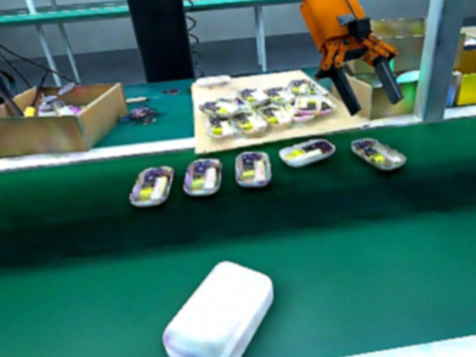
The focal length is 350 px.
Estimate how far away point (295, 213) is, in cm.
43.7
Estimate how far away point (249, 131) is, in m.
0.61
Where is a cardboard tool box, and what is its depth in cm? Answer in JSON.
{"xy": [45, 134], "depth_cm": 60.0}
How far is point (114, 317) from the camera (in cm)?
32.3
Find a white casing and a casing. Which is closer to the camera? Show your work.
White casing: at (215, 334), depth ~ 27.2 cm
Casing: at (220, 107), depth ~ 68.3 cm
Comparison: 27.2 < 68.3
Closer: white casing
